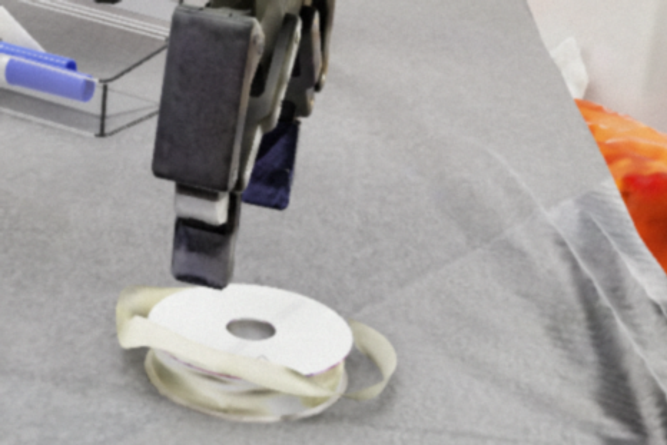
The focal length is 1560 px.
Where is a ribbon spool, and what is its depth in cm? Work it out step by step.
Location: (285, 352)
Edges: (147, 354), (394, 354)
Span in pixels = 394 - 147 = 247 px
True span ≈ 10.1 cm
Distance = focal length · true span / span in pixels = 1560 · 10.1 / 247 = 63.8 cm
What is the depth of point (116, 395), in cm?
61.0
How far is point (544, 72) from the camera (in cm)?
108.6
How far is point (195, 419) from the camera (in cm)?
60.2
